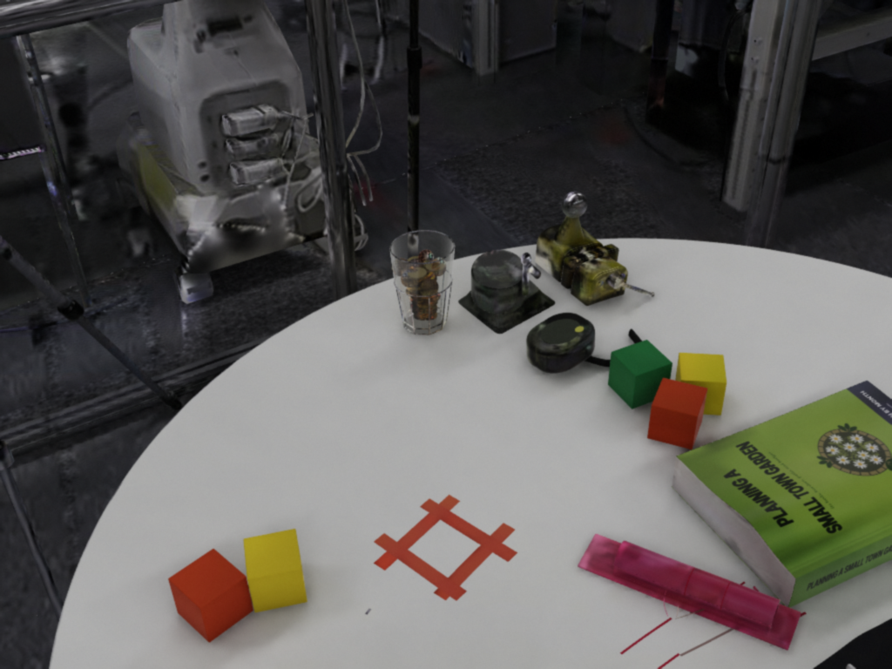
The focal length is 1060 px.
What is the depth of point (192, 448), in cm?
116.1
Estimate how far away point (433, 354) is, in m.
1.282
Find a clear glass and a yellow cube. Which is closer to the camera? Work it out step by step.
Clear glass: at (422, 312), depth: about 128.2 cm
Yellow cube: at (280, 548), depth: about 97.9 cm
Depths: 97.9 < 128.2
Closer: yellow cube
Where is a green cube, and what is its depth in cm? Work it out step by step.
Location: (640, 380)
Edges: (616, 392), (658, 350)
Size in pixels = sqrt((658 - 616)^2 + (392 - 350)^2) = 59 px
Real size: about 6.8 cm
Distance = focal length * real size / size in pixels = 1060 * 6.8 / 59 = 122.2 cm
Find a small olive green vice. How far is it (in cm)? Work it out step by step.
Location: (565, 261)
Edges: (558, 282), (611, 243)
Size in pixels = sqrt((611 - 558)^2 + (282 - 243)^2) = 66 px
Real size: about 8.6 cm
Distance = focal length * real size / size in pixels = 1060 * 8.6 / 66 = 138.1 cm
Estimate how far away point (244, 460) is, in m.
1.144
